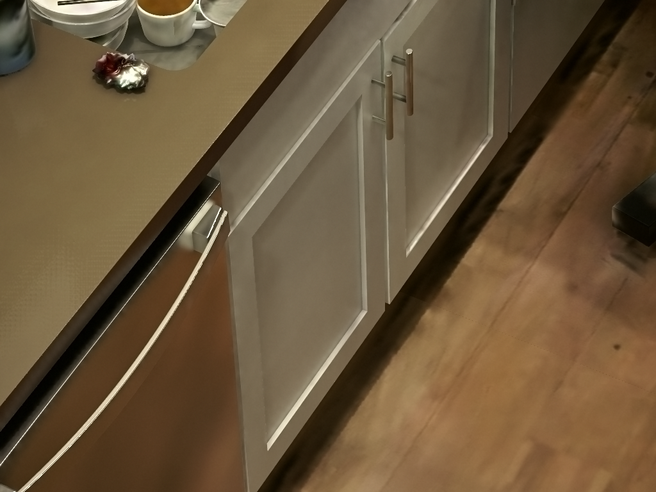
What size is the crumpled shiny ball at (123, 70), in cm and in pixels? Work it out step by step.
Physical span ~ 7.1 cm
Edge pixels: (95, 65), (147, 75)
Span in the image = sqrt((147 - 95)**2 + (75 - 65)**2) = 53 px
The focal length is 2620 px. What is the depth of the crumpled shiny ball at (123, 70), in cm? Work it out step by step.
Depth = focal length * physical span / span in the image = 2620 * 7.1 / 53 = 351.0 cm
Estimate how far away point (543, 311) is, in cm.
429.9
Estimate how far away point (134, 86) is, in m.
3.332
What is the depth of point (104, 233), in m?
3.181
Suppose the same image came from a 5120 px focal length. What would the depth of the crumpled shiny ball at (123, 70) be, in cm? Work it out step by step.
Depth = focal length * physical span / span in the image = 5120 * 7.1 / 53 = 685.9 cm
